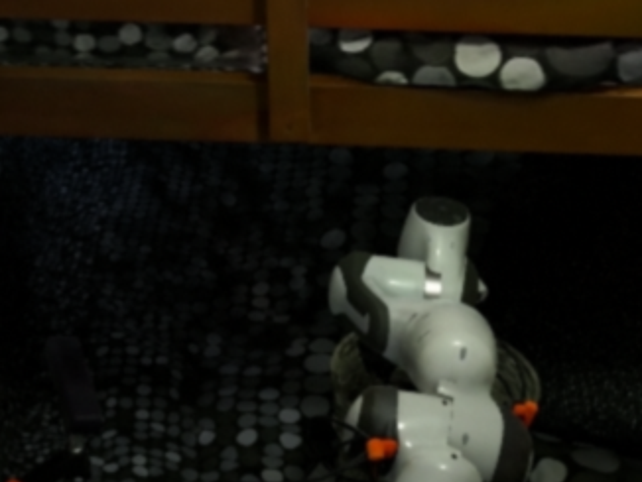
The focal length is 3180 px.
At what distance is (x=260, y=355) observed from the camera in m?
4.661

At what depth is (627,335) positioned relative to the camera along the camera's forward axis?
176.37 inches

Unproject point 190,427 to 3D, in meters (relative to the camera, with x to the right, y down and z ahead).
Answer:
(-0.186, 0.266, 4.519)

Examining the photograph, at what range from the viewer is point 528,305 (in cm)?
453.6

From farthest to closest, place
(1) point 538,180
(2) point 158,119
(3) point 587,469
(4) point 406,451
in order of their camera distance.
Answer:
(1) point 538,180 → (3) point 587,469 → (2) point 158,119 → (4) point 406,451

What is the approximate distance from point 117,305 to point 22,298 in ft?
0.483

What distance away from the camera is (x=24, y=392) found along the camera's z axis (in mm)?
4571

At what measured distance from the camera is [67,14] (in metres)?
3.899

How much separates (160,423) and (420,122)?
78.1 centimetres

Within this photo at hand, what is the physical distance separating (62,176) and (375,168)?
0.497 metres

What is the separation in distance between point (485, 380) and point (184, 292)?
121.9 centimetres

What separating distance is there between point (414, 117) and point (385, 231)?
954 millimetres

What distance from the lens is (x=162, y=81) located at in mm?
3949

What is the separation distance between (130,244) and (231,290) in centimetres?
17.7

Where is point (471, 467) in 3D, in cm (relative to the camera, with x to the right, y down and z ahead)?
(16.7, 25.1, 351.8)

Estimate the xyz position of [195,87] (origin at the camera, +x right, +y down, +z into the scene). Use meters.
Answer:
(-0.155, -0.191, 3.950)

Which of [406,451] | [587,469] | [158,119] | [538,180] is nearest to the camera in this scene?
[406,451]

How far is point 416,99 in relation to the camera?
3.940m

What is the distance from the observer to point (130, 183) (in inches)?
196.61

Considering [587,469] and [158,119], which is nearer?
[158,119]

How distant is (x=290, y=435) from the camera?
449.0 cm

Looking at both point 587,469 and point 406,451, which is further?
point 587,469
